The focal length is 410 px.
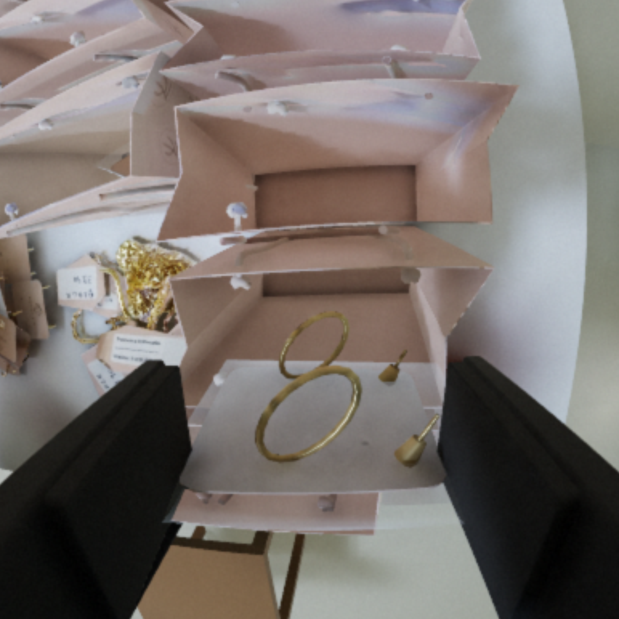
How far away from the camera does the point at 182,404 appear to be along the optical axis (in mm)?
71

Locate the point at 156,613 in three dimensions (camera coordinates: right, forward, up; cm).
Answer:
(-41.4, 81.8, -78.7)

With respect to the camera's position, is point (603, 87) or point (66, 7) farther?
point (603, 87)

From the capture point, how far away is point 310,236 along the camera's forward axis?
7.77 inches

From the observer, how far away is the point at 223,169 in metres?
0.180

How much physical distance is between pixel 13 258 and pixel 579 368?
1269mm

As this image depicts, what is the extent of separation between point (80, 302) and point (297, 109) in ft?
0.810

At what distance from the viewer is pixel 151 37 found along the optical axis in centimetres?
12.6

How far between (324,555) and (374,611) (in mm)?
393

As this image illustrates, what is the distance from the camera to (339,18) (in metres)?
0.141

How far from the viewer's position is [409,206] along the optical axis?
10.11 inches

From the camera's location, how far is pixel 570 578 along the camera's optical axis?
0.098 feet

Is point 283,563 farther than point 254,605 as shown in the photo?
Yes

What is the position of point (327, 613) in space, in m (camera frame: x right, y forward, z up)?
(0.073, 1.323, -1.208)

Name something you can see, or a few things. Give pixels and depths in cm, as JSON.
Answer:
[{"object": "pink paper gift bag", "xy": [363, 146], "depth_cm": 20.0}, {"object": "earring card", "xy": [360, 470], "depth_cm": 6.8}]

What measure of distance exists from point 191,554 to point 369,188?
32.10 inches

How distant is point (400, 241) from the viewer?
14.1cm

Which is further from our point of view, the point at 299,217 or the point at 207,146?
the point at 299,217
